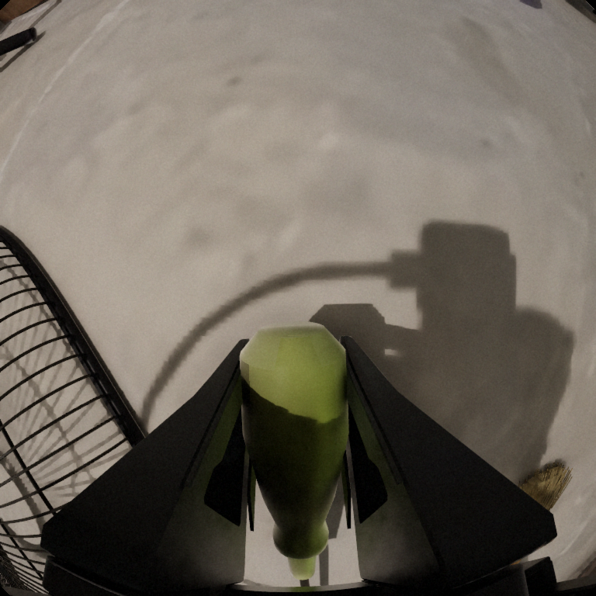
From the camera's viewpoint, is the yellow paint brush at x=550, y=479 closer in than the green screwdriver at x=310, y=446?
A. Yes
B. No

B

How far does the surface at x=466, y=452 sit from the surface at x=417, y=507?
A. 0.015 meters
B. 0.057 meters
C. 0.030 meters

A

Between the surface at x=323, y=479 and the black fan cage at x=92, y=362, which is at greater depth?
A. the surface at x=323, y=479
B. the black fan cage at x=92, y=362

B

Please determine how far apart the yellow paint brush at x=550, y=479 and the black fan cage at x=92, y=362 are.
A. 0.173 meters
B. 0.447 meters
C. 0.278 meters

C

